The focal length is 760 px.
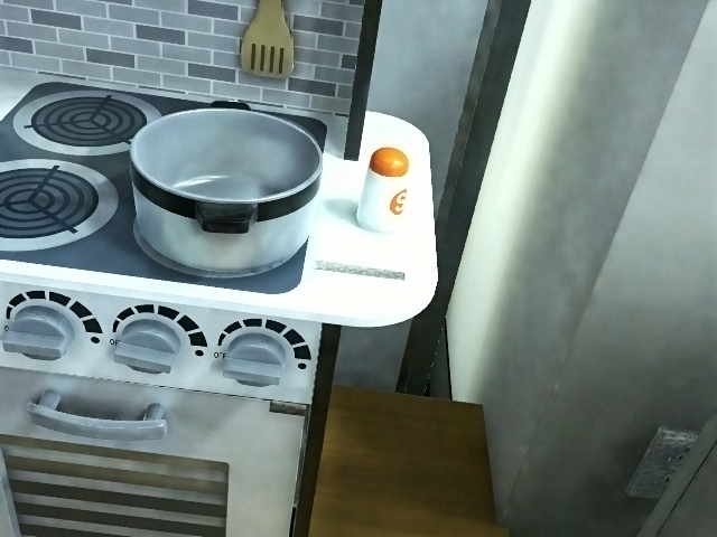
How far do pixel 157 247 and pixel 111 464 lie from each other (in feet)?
0.736

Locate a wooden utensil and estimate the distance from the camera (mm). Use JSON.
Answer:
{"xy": [263, 56], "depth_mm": 658}

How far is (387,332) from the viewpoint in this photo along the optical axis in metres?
1.169

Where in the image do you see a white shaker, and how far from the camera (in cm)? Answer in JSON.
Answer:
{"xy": [389, 173], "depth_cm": 52.3}

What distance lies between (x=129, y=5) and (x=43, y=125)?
129 mm

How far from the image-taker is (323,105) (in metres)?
0.692

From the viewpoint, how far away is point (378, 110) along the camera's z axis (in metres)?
0.952

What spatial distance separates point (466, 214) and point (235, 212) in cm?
62.5

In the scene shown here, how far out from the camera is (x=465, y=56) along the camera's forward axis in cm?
90.6

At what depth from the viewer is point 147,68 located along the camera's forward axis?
0.678 metres

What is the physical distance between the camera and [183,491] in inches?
24.72

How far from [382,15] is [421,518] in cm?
62.4

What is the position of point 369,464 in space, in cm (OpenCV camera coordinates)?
(1.4, 26.6, 102.5)

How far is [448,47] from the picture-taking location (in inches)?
35.45

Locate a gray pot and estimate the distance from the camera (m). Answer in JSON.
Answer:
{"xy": [263, 176], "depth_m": 0.568}

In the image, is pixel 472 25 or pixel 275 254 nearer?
pixel 275 254

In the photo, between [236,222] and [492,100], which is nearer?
[236,222]

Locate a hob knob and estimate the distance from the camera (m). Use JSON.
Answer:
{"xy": [35, 324], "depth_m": 0.491}

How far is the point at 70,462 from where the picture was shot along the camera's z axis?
0.613 metres

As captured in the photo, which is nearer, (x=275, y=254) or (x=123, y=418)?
(x=275, y=254)

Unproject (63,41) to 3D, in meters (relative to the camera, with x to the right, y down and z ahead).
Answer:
(-0.260, -0.200, 0.667)
